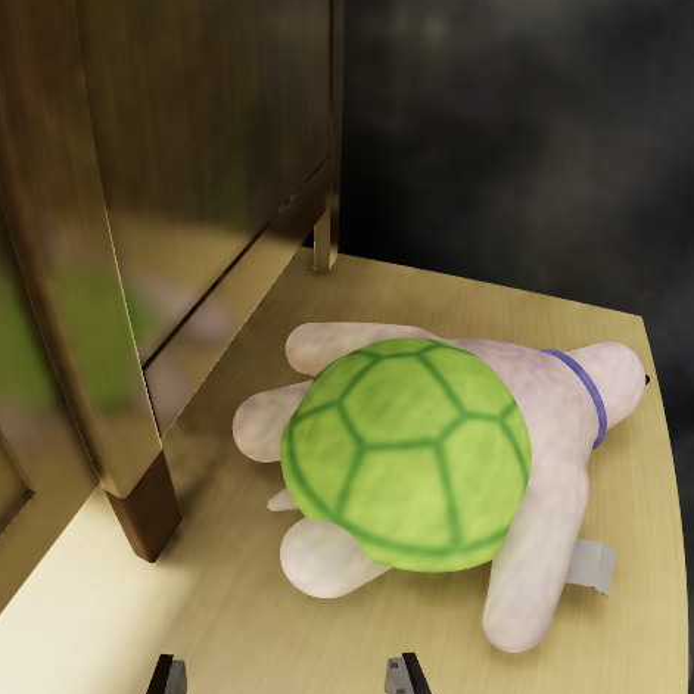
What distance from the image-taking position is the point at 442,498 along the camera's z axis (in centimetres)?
23.2

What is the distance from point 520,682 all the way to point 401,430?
6.26 inches

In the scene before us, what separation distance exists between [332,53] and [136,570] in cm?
40.0

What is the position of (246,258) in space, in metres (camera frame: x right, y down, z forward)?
(-0.060, -0.053, 0.316)

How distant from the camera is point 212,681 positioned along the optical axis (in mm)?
234

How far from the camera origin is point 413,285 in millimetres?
517

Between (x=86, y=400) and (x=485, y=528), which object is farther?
(x=485, y=528)

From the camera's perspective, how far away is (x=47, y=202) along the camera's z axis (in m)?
0.143

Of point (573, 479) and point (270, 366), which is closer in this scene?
point (573, 479)

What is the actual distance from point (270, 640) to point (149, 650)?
65 millimetres

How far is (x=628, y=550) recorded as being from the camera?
0.303 meters

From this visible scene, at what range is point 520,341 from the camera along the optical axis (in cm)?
46.0

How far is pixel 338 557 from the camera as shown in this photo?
0.231 meters

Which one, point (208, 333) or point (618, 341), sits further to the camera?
point (618, 341)

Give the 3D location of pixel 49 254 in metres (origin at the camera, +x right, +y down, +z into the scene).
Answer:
(-0.094, -0.029, 0.150)

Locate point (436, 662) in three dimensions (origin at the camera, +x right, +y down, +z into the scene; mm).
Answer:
(52, 168, 251)

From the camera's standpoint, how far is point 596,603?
276mm

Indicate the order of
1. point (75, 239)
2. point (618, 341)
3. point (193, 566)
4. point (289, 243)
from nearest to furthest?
point (75, 239) < point (193, 566) < point (289, 243) < point (618, 341)

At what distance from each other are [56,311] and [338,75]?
13.54 inches

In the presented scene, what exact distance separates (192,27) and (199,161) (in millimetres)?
65

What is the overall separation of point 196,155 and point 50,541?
0.189m

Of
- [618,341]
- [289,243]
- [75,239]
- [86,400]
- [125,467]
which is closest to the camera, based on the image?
[75,239]

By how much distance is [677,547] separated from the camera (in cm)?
30.2
